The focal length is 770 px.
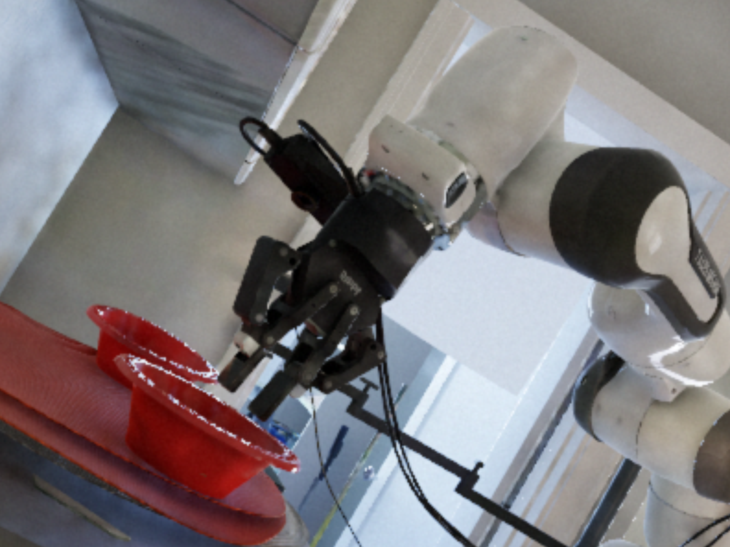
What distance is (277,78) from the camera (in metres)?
0.812

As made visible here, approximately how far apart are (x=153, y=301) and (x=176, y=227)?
0.564 feet

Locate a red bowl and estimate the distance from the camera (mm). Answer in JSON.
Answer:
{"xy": [205, 437], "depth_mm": 475}

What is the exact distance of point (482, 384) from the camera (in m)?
2.441

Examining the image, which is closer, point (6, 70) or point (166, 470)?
point (166, 470)

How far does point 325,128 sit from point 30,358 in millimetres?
1247

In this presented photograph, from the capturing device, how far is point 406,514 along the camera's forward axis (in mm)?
2381

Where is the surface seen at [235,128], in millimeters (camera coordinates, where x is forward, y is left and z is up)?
(1159, 199, 222)

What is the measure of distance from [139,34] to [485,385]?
1.728m

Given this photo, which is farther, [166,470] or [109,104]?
[109,104]

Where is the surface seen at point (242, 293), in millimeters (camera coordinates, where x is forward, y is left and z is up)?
(521, 84, -14)

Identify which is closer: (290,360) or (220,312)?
(290,360)

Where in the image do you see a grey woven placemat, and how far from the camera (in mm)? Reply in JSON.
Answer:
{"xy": [290, 536], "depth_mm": 588}

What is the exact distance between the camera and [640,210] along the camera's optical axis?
21.17 inches

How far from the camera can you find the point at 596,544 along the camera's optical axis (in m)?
1.385

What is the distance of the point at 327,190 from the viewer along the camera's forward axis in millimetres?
608

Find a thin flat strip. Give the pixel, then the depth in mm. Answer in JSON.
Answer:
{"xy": [94, 518], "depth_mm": 409}

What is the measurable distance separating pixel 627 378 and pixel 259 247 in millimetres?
526

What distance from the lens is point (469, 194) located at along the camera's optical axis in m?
0.543

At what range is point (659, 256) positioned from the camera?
56.2 cm
